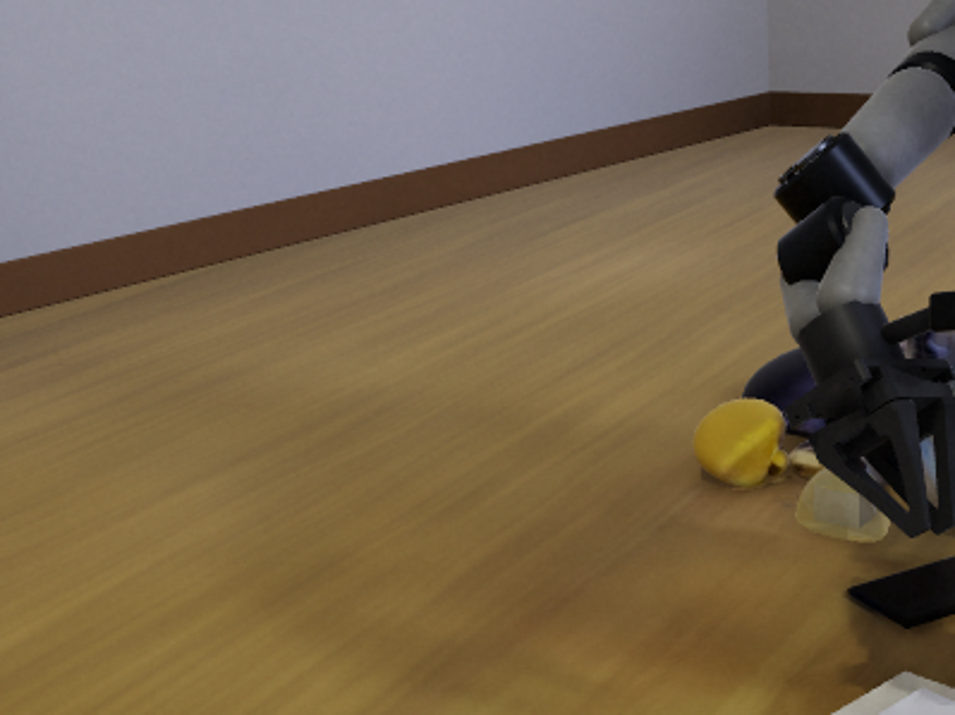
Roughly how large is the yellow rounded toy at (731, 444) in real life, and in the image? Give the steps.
Physical size ≈ 9.0 cm
Endpoints: (694, 449), (784, 438)
Size in pixels = √((784 - 694)² + (449 - 438)²) = 91 px
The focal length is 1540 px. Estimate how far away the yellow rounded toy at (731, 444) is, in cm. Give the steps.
Distance from the camera = focal length · physical size / size in pixels = 1540 · 9.0 / 91 = 152.3 cm
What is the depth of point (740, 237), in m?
2.545
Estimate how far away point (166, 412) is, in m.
1.826
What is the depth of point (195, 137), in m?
2.552
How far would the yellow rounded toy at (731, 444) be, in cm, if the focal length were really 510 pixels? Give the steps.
Distance from the camera = focal length · physical size / size in pixels = 510 · 9.0 / 91 = 50.4 cm
